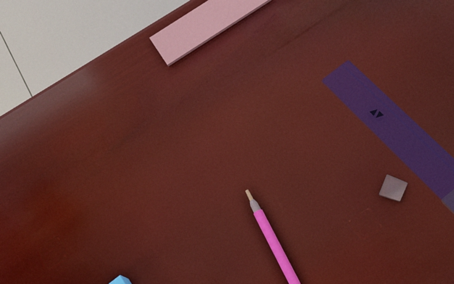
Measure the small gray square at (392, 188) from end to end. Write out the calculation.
True size ≈ 1.6 cm
Opposite edges: (382, 184), (403, 193)
Size in the image = √((403 − 382)² + (193 − 184)²) = 23 px
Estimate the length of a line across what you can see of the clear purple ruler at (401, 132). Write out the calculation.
True size ≈ 2.9 cm
Opposite edges: (387, 147), (413, 121)
Size in the image = √((413 − 387)² + (147 − 121)²) = 37 px
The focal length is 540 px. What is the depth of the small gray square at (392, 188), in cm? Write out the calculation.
Distance = focal length × true size ÷ size in the image = 540 × 1.6 ÷ 23 = 37.6 cm
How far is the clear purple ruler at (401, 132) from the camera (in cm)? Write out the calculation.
Distance = focal length × true size ÷ size in the image = 540 × 2.9 ÷ 37 = 42.3 cm
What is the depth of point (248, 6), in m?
0.47
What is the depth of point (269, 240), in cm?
38.7
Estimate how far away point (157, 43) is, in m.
0.48
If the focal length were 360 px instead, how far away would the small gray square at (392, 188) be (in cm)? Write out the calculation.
Distance = focal length × true size ÷ size in the image = 360 × 1.6 ÷ 23 = 25.0 cm
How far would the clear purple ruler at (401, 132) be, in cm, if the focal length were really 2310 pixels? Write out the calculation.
Distance = focal length × true size ÷ size in the image = 2310 × 2.9 ÷ 37 = 181.1 cm
